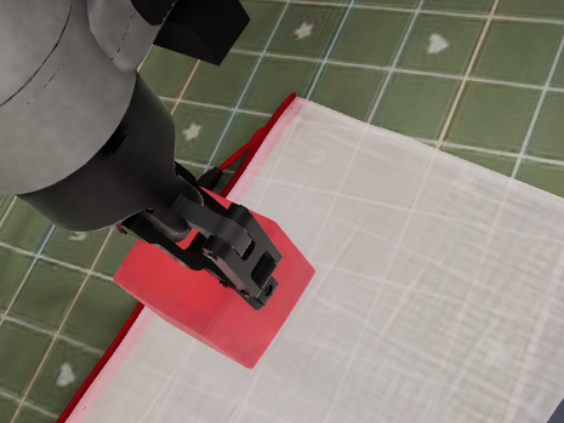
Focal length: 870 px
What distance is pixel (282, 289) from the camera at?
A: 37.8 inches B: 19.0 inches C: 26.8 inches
B

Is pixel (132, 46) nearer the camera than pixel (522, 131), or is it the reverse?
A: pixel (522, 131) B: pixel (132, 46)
B

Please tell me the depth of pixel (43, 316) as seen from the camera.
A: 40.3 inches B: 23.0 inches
B

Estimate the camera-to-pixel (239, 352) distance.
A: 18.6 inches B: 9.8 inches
A

